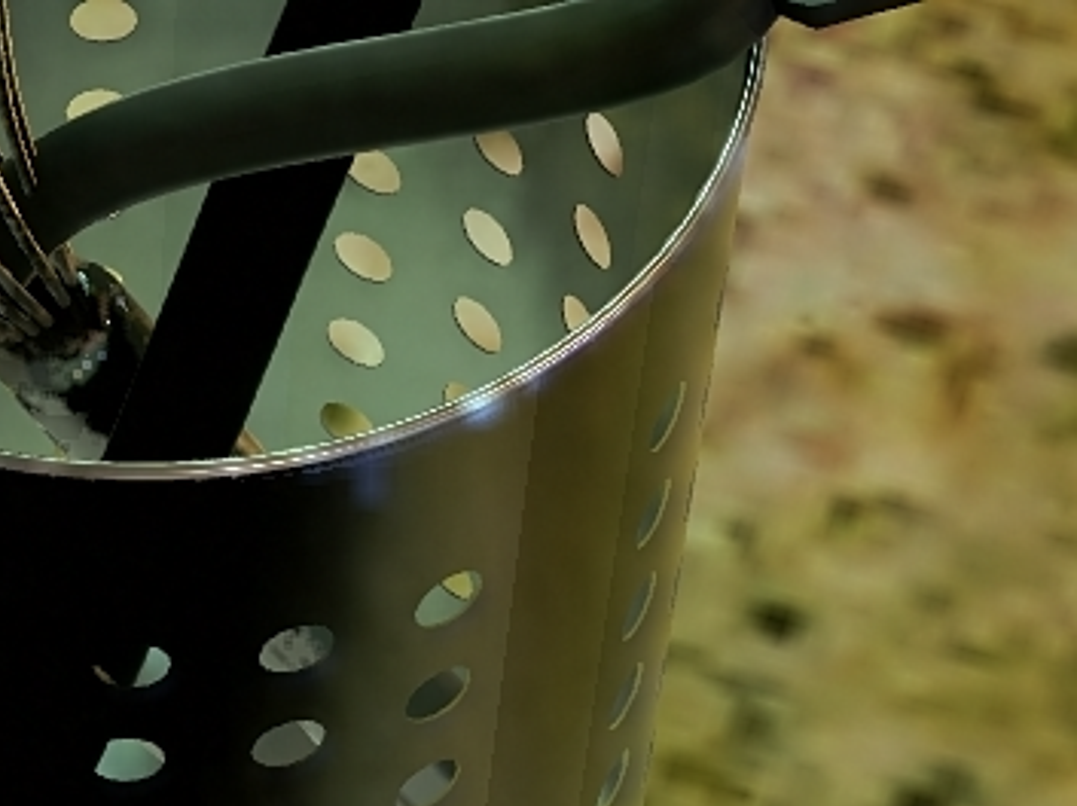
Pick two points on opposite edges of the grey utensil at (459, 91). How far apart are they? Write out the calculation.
True size ~ 1.1 cm
Opposite edges: (442, 25), (472, 137)
Size in the image = sqrt((472 - 442)**2 + (137 - 25)**2) = 116 px
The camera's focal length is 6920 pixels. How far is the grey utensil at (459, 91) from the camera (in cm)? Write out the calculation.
Distance = focal length * true size / size in the image = 6920 * 1.1 / 116 = 65.6 cm
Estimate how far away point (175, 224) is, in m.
0.780
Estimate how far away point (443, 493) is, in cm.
63.7
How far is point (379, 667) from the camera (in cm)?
65.5
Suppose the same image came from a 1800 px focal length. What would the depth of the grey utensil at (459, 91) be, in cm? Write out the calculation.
Distance = focal length * true size / size in the image = 1800 * 1.1 / 116 = 17.1 cm
